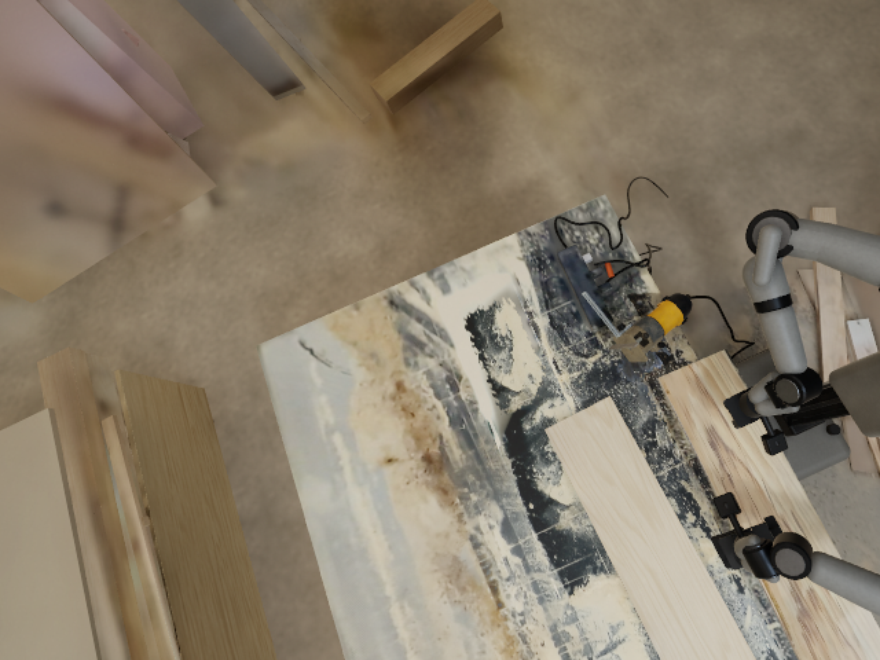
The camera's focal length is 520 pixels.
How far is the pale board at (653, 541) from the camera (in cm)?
121.8
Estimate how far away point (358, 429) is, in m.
1.383
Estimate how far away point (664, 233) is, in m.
2.381
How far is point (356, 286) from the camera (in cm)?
249.2
